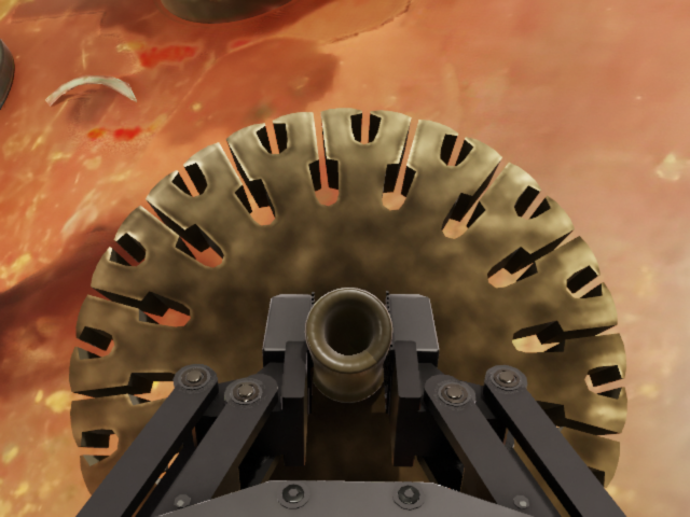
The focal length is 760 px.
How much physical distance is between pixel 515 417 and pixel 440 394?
0.013 meters

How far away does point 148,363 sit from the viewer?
178mm

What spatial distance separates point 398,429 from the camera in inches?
5.22

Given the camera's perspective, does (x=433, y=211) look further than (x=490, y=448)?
Yes

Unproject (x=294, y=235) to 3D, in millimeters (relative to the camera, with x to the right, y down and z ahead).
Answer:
(-12, -6, 186)

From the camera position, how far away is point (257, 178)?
19.0cm

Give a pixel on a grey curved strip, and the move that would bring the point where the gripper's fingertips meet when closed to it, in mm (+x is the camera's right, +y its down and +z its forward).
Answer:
(106,81), offset (-139, -114, 276)

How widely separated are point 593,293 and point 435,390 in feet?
0.251

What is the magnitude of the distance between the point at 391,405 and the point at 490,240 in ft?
0.197

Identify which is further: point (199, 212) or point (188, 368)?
point (199, 212)

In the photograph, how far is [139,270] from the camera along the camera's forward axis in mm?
184

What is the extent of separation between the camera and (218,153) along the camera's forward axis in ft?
0.629

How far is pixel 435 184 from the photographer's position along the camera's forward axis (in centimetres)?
18.9

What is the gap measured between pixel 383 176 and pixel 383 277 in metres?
0.026

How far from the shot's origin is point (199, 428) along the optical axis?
0.131 m

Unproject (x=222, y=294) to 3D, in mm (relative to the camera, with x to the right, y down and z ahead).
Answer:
(-29, 9, 182)

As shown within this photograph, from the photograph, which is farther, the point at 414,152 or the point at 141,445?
the point at 414,152

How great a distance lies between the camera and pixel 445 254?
185 millimetres
